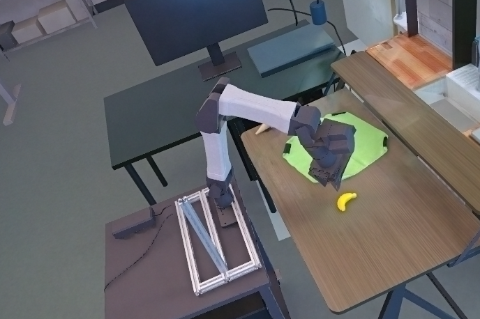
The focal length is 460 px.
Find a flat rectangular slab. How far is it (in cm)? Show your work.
Pixel: (303, 44)
Opposite edges: (254, 63), (327, 34)
Apparent size = sqrt((327 - 254)^2 + (63 - 34)^2) = 79 px
Physical size: about 36.3 cm
Depth = focal length * physical size / apparent size = 460 * 36.3 / 79 = 211.4 cm
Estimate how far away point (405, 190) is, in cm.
126.0
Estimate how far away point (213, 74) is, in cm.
215.4
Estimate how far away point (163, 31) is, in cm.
201.6
